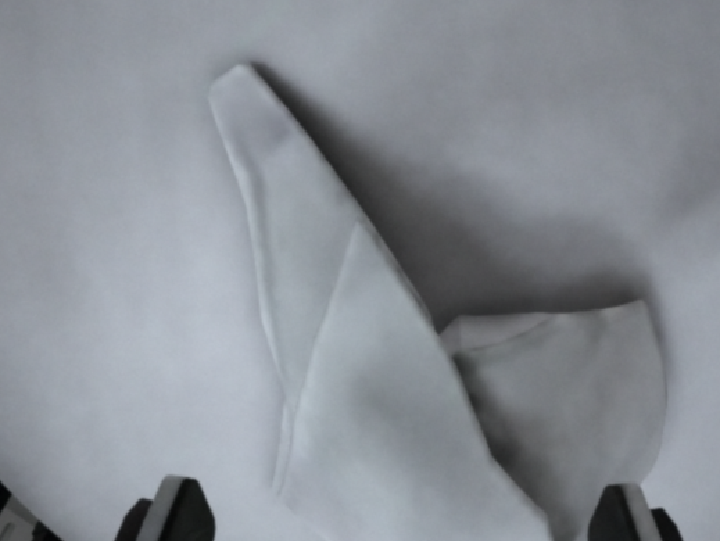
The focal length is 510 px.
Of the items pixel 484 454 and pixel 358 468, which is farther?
pixel 358 468

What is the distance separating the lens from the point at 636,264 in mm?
154

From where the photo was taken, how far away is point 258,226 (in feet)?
0.508

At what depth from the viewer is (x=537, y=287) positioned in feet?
0.532

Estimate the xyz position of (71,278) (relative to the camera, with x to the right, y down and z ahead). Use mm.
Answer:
(-115, 4, 181)

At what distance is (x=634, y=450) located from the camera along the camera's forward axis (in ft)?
0.508

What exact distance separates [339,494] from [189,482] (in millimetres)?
90

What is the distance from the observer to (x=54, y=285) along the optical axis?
0.604 ft

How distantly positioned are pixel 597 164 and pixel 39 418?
286mm

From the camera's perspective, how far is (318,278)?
151mm

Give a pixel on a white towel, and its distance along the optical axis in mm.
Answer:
(372, 416), 140 mm

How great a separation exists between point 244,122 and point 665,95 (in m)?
0.124

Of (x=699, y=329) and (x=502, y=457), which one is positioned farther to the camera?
(x=699, y=329)

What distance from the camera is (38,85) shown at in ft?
0.470

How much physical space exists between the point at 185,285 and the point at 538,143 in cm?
12.8

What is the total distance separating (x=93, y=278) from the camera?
0.589 feet

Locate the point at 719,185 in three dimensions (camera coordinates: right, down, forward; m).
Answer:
(0.118, -0.028, 0.136)

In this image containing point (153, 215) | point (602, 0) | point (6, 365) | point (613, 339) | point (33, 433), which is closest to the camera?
point (602, 0)
